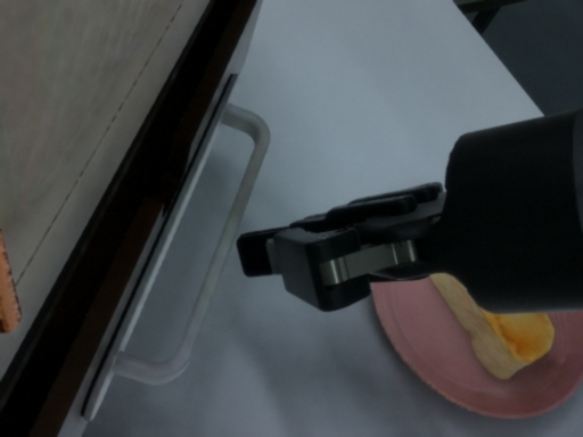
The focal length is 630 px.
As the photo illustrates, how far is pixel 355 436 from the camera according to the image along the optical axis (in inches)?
17.97

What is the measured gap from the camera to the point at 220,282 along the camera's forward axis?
19.26 inches

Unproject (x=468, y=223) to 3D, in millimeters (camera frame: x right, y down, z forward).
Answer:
(63, 2, 225)

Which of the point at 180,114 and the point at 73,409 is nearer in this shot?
the point at 73,409

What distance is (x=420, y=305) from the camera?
0.521 meters

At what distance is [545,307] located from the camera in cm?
23.2

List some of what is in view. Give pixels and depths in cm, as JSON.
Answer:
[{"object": "dark brown drawer cabinet", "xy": [189, 123], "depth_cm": 30.6}]

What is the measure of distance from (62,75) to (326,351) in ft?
1.168

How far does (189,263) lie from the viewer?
0.490 m

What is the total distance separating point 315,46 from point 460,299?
0.992ft

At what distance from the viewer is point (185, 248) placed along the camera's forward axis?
496 mm

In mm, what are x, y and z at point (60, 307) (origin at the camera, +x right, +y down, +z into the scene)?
(-117, 45, 320)

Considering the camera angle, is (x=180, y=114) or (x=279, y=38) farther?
(x=279, y=38)

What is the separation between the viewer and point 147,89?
10.54 inches

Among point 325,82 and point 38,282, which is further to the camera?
point 325,82

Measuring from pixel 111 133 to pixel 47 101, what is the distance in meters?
0.071

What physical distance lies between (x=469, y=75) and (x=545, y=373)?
13.20 inches

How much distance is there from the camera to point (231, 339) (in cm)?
46.8
